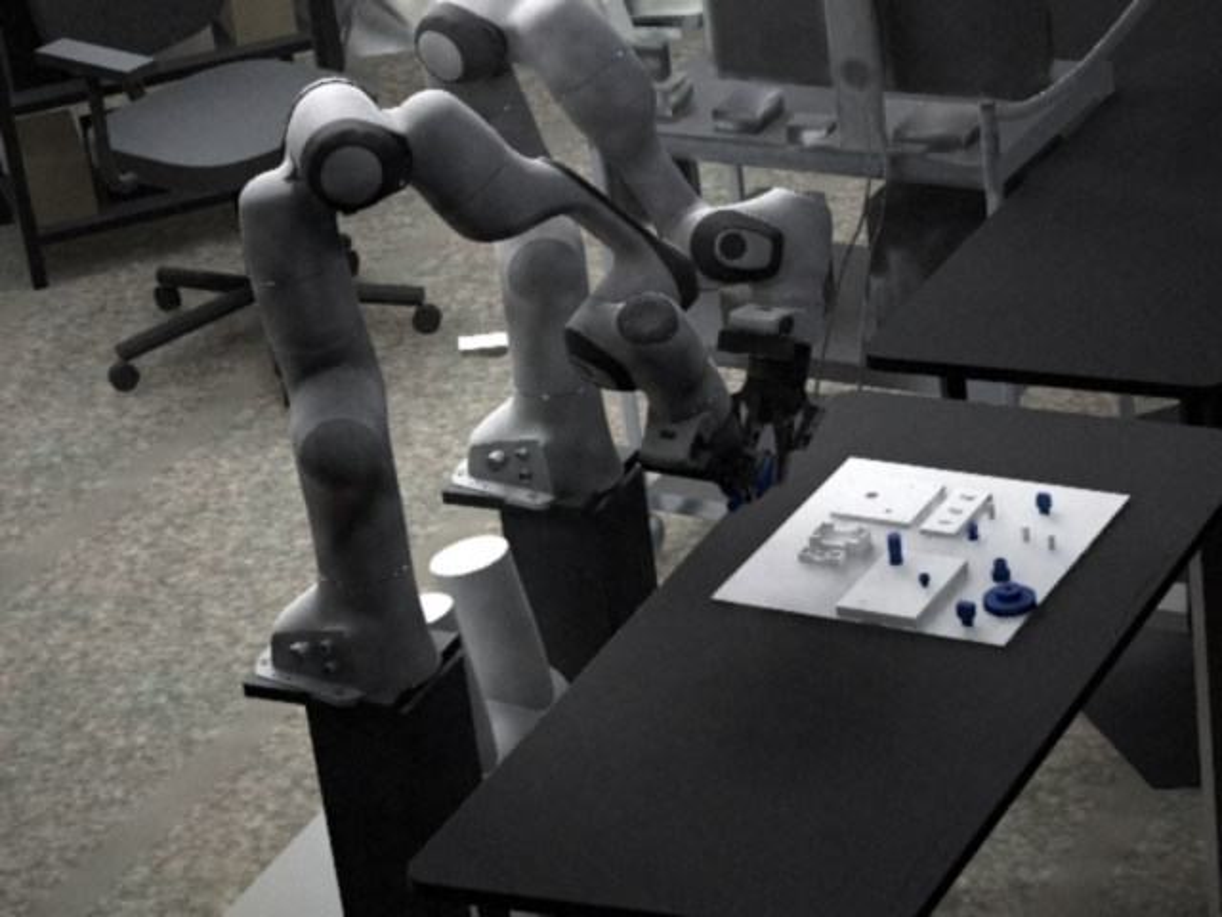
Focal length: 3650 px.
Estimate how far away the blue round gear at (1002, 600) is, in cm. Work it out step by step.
Real size: about 6.2 cm
Opposite edges: (983, 600), (1036, 600)
Size in pixels = 1036 - 983 = 53 px
Distance = focal length * real size / size in pixels = 3650 * 6.2 / 53 = 427.0 cm
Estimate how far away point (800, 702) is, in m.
4.15
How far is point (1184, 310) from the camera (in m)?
5.00
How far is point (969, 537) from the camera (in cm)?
443.1
